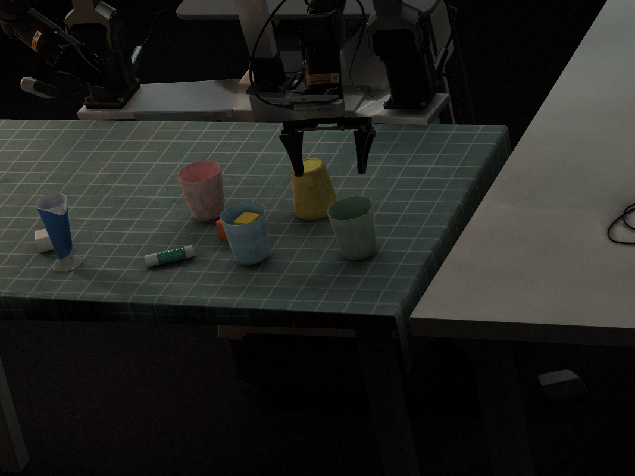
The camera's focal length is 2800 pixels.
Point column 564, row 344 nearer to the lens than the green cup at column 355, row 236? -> No.
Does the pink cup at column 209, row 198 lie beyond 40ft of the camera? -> No.
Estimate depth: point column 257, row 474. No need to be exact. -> Roughly 18ft.
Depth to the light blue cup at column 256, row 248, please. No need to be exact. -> It's roughly 15ft from the lens.
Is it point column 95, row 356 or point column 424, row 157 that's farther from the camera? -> Point column 95, row 356, it's more distant.
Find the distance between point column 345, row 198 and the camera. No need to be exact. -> 15ft, roughly.
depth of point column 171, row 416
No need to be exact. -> The camera is 18ft from point column 171, row 416.
